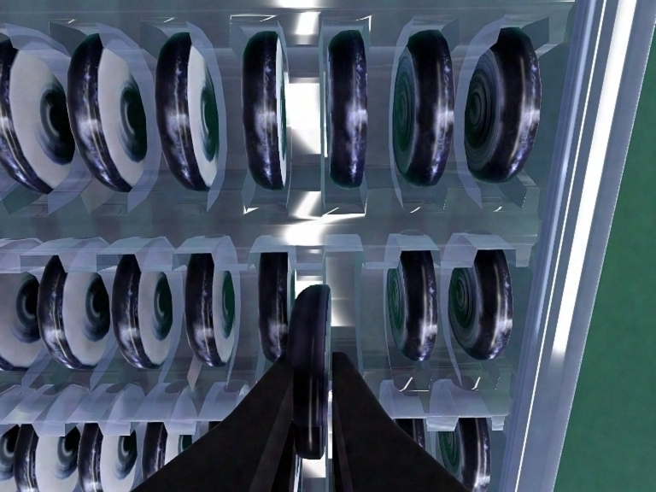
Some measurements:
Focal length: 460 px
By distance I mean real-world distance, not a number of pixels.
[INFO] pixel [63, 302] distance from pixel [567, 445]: 194 mm
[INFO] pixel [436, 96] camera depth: 103 mm
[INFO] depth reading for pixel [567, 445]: 190 mm
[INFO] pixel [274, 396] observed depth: 77 mm
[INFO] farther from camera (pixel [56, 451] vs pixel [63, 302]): pixel [56, 451]
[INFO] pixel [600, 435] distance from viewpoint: 188 mm
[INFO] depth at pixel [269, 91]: 101 mm
